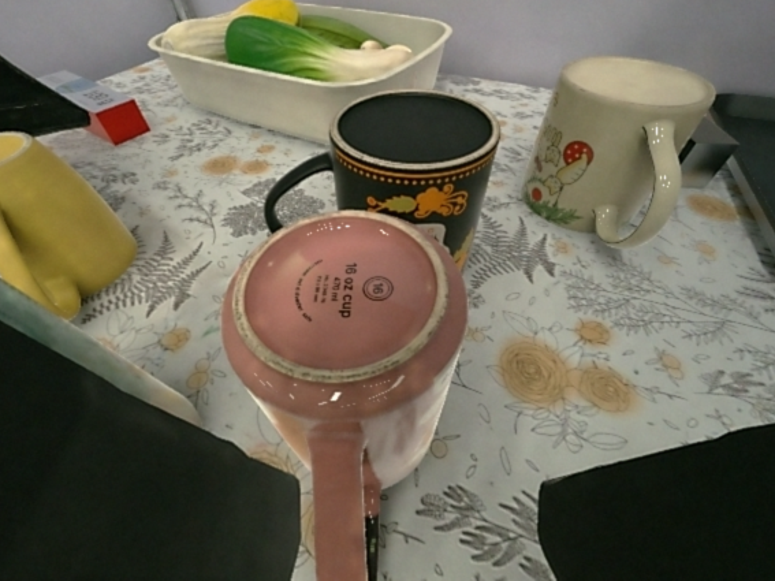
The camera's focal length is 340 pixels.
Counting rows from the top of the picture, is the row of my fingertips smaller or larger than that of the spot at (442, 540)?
Smaller
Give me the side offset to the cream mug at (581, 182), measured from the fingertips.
Right 15.3 cm
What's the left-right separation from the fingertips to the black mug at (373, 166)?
Left 1.0 cm
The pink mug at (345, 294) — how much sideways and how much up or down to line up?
Left 1.9 cm / up 2.1 cm
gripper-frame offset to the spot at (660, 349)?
Right 17.8 cm / down 3.4 cm / forward 15.8 cm
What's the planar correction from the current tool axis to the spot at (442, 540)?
Right 2.2 cm / down 10.1 cm
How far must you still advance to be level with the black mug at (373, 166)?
11.9 cm
